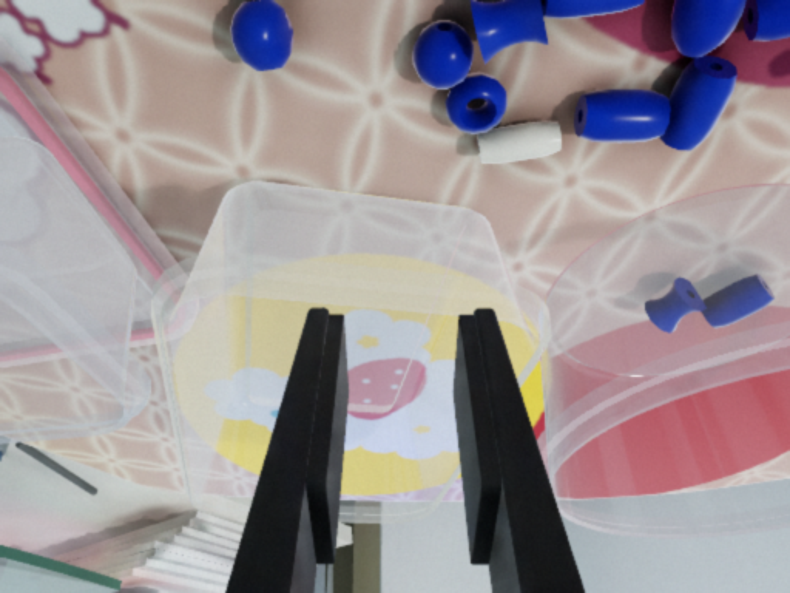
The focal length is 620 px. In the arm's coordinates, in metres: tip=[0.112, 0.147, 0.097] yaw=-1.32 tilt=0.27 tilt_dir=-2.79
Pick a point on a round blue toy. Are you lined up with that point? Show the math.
Round blue toy: pixel (259, 47)
Going straight down, the gripper lands at: (390, 112)
Offset right in the picture ~ -0.031 m
Offset up in the picture ~ 0.031 m
Picture right, in the arm's axes = (cos(yaw), sin(yaw)) = (cos(-1.32), sin(-1.32)) = (0.248, -0.969)
Picture up, in the arm's axes = (-sin(yaw), cos(yaw)) = (0.969, 0.248)
Move = offset right * picture right + offset up * picture up = -0.031 * (0.248, -0.969) + 0.031 * (0.969, 0.248) = (0.022, 0.038) m
New position = tip + move = (0.112, 0.147) + (0.022, 0.038) = (0.134, 0.185) m
Distance to move = sqrt(0.022**2 + 0.038**2) = 0.044 m
Lined up (within 0.02 m)? 0.044 >= 0.02, so no
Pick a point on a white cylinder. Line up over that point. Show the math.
White cylinder: pixel (526, 145)
Going straight down, the gripper lands at: (390, 112)
Offset right in the picture ~ 0.040 m
Offset up in the picture ~ -0.004 m
Picture right, in the arm's axes = (cos(yaw), sin(yaw)) = (cos(-1.32), sin(-1.32)) = (0.248, -0.969)
Picture up, in the arm's axes = (-sin(yaw), cos(yaw)) = (0.969, 0.248)
Move = offset right * picture right + offset up * picture up = 0.040 * (0.248, -0.969) + (-0.004) * (0.969, 0.248) = (0.006, -0.040) m
New position = tip + move = (0.112, 0.147) + (0.006, -0.040) = (0.118, 0.107) m
Distance to move = sqrt(0.006**2 + (-0.040)**2) = 0.040 m
Lined up before the move (within 0.02 m)? 0.040 >= 0.02, so no
